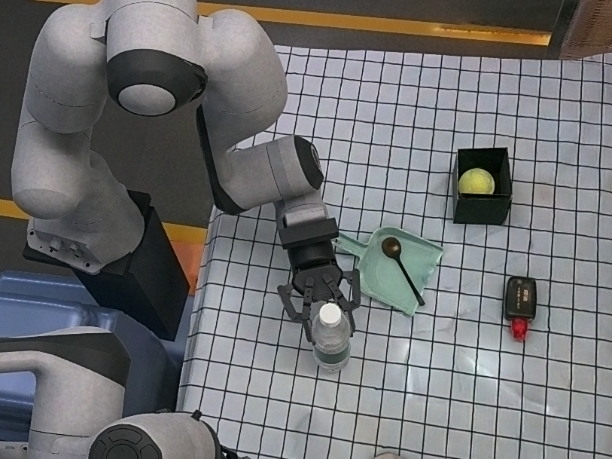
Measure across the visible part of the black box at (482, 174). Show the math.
True size ≈ 13.9 cm
Edges: (482, 147), (482, 224)
Size in pixels = 224 - 147 = 77 px
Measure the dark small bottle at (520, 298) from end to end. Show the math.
True size ≈ 7.2 cm
Edges: (518, 317), (523, 277)
Size in pixels = √((523 - 518)² + (317 - 277)²) = 40 px
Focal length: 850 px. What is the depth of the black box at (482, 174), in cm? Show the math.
Distance = focal length × true size / size in pixels = 850 × 13.9 / 77 = 153.4 cm
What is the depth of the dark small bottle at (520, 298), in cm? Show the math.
Distance = focal length × true size / size in pixels = 850 × 7.2 / 40 = 153.0 cm
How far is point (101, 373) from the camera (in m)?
0.89
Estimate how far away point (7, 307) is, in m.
1.54
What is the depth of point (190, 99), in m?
1.02
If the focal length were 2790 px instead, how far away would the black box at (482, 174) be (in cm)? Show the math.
Distance = focal length × true size / size in pixels = 2790 × 13.9 / 77 = 503.6 cm
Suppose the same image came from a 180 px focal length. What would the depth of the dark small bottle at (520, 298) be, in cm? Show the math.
Distance = focal length × true size / size in pixels = 180 × 7.2 / 40 = 32.4 cm
